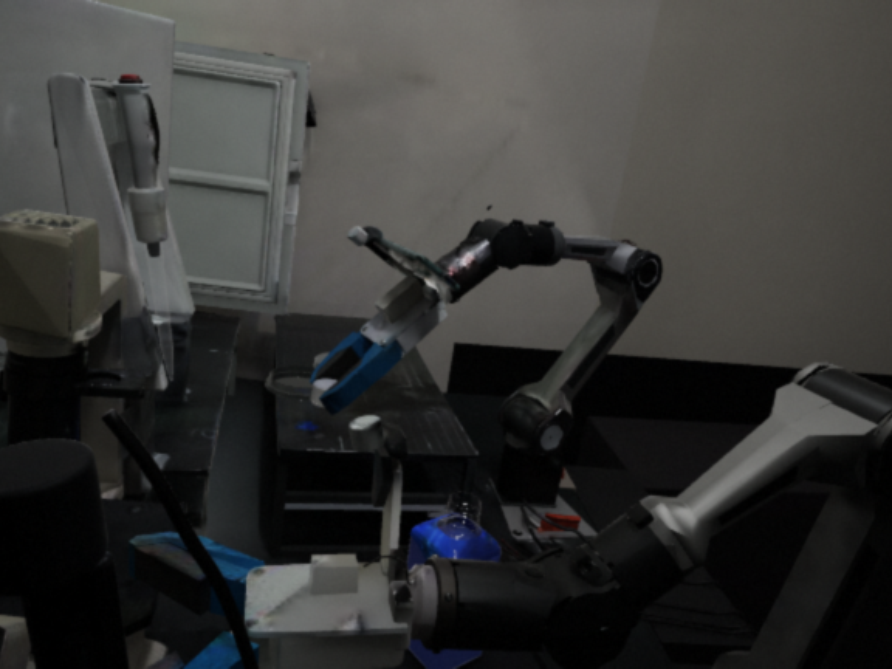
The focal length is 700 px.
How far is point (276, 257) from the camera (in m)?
1.224
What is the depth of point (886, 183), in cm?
157.2
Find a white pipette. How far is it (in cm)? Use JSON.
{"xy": [143, 127], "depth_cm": 70.8}
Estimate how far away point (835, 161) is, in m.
1.531
